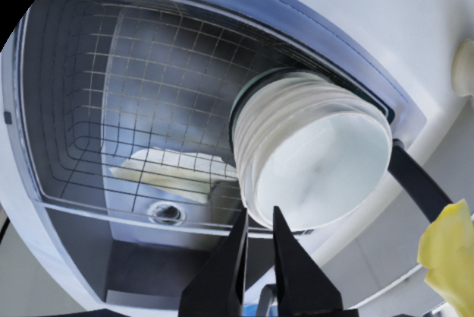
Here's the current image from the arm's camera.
### Estimate the distance from the camera to the bowl seen at 296,81.
A. 0.196 m
B. 0.139 m
B. 0.139 m

### How far do the arm's fingertips sit from the sink dish rack seen at 377,83?
A. 0.149 m
B. 0.300 m
A. 0.149 m

### How far away is pixel 343,178 from the hand's fingertips?
A. 0.108 m
B. 0.212 m
C. 0.055 m
A. 0.108 m

### Determine how far the end effector tips are from pixel 386,143.
A. 0.110 m
B. 0.023 m
C. 0.050 m
A. 0.110 m

### In order to align with the bowl seen at 296,81, should the arm translate left or right?
A. left
B. right
B. right

### Give the lateral move that would center the gripper on pixel 227,44.
A. left by 0.053 m
B. right by 0.053 m
A. left by 0.053 m

